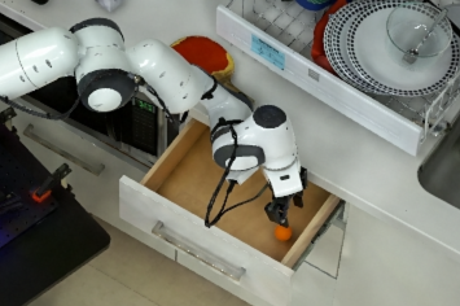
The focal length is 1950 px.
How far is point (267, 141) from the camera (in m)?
4.166
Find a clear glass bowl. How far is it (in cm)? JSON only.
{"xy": [411, 16], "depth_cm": 448.0}
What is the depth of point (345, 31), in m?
4.499
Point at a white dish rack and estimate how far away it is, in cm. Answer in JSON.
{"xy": [381, 121], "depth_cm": 436.4}
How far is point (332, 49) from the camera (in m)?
4.472
